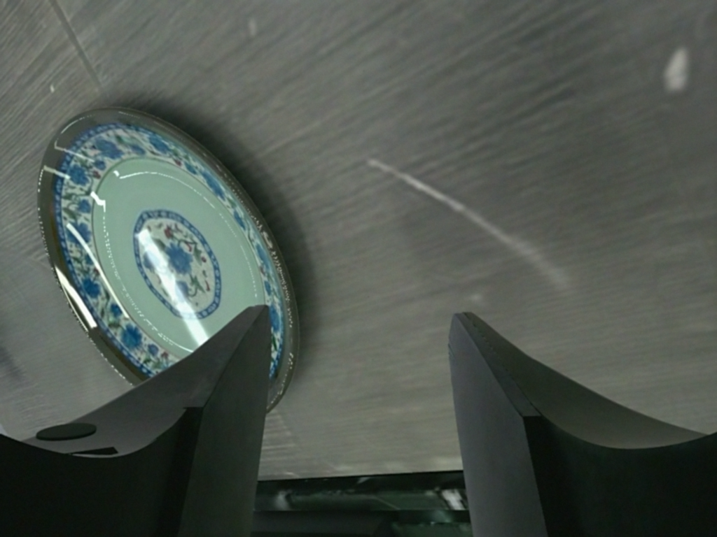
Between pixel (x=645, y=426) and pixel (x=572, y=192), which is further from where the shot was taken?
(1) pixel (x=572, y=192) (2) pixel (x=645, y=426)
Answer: 1
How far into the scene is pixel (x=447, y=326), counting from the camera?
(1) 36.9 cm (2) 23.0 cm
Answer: 2
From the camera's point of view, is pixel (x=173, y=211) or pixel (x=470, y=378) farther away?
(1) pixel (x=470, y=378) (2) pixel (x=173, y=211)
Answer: 2
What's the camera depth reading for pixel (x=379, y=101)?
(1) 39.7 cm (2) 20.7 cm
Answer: 2
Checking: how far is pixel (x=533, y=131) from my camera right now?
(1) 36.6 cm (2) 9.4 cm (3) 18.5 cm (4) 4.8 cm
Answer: 3
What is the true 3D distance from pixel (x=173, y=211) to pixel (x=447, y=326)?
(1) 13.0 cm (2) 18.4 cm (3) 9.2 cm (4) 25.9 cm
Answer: 1
